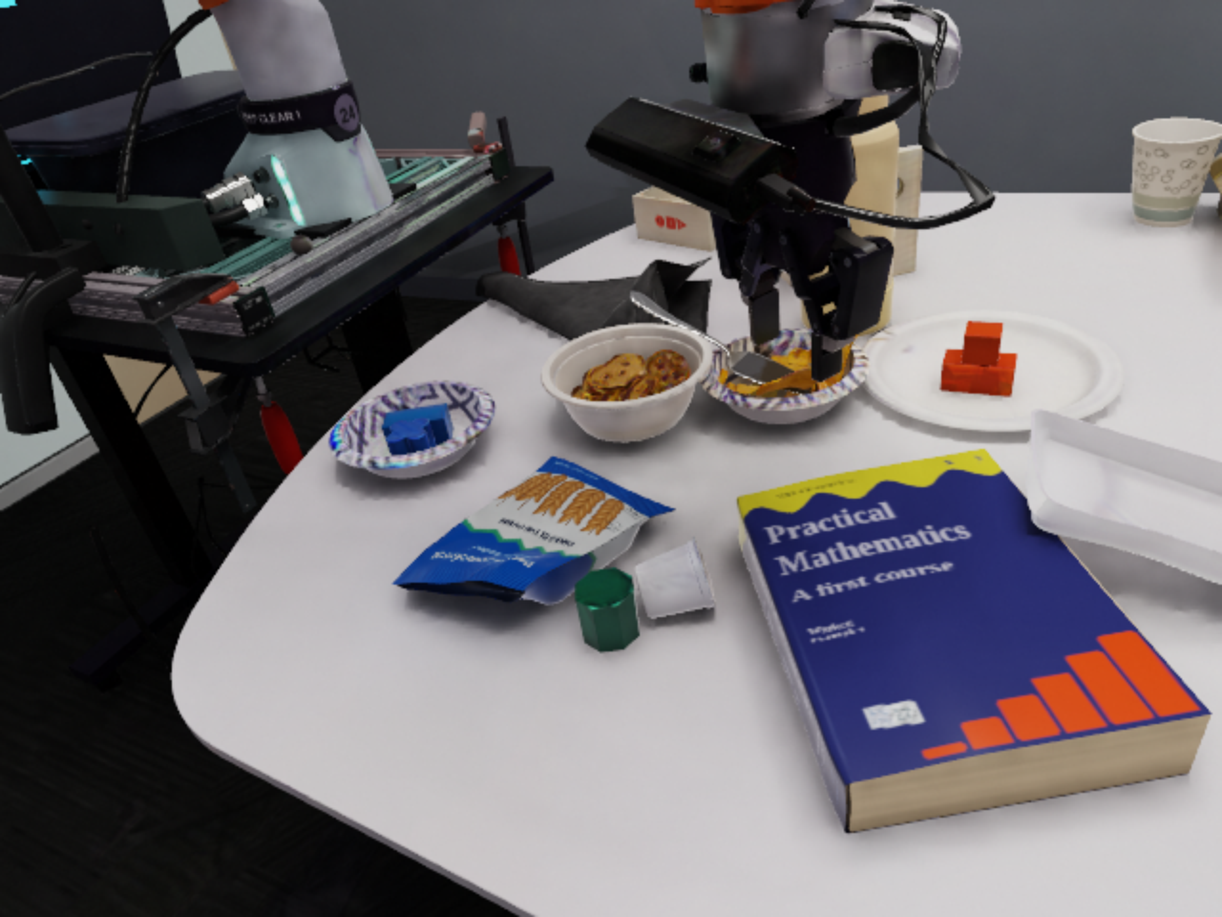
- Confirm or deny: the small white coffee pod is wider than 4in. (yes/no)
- no
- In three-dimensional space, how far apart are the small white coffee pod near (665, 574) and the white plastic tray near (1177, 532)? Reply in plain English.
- Measured in 3D, the distance from the small white coffee pod near (665, 574) to the white plastic tray near (1177, 532) is 12.7in.
